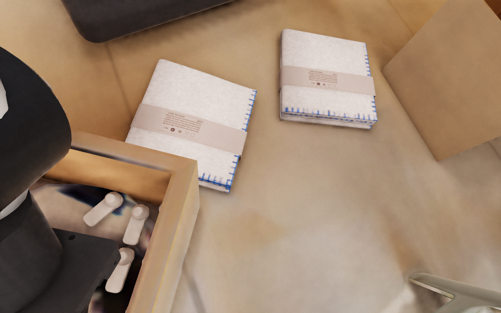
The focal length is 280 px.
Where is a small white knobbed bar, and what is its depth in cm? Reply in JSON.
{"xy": [137, 217], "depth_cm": 32.0}
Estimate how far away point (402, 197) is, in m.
0.468
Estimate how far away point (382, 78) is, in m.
0.551
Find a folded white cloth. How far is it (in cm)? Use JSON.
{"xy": [179, 100], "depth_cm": 43.0}
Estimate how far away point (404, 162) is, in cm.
49.2
